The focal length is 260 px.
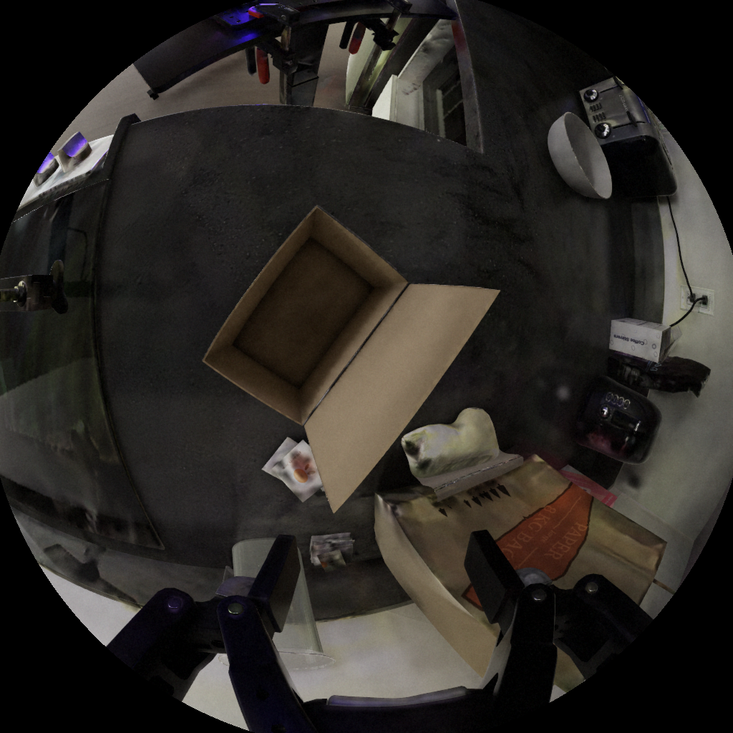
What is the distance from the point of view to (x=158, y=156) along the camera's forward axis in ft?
0.50

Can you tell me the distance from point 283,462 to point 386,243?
0.852ft

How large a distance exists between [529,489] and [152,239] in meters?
0.54

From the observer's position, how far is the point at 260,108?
17.1 cm

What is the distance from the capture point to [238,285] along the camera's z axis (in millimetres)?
222

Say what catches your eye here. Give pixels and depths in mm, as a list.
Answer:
- black appliance (616, 410): 360 mm
- cardboard box (326, 366): 225 mm
- bowl (570, 159): 228 mm

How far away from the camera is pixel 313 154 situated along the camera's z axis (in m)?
0.21

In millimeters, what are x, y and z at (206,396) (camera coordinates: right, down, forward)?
(-166, 32, 238)

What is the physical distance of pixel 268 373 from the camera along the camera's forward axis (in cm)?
23.6

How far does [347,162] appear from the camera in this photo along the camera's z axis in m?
0.22

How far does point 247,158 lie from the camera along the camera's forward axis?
188mm

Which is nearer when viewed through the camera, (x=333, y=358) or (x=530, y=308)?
(x=333, y=358)

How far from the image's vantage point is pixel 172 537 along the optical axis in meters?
0.26

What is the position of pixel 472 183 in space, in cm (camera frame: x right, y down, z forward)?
(13.4, -23.0, 25.8)

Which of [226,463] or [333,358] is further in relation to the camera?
[226,463]

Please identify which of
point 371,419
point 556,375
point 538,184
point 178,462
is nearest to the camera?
point 371,419

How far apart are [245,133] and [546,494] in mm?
560

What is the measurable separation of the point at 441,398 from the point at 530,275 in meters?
0.22
